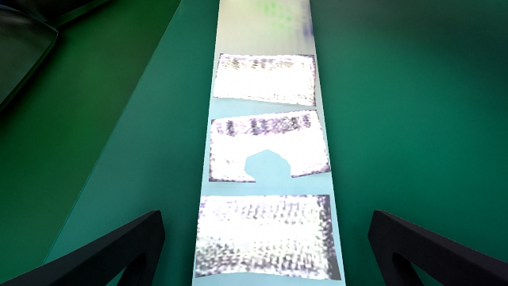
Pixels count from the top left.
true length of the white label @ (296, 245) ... 5.8 cm
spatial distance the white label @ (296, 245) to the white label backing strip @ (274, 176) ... 3.1 cm
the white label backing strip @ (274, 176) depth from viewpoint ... 10.3 cm
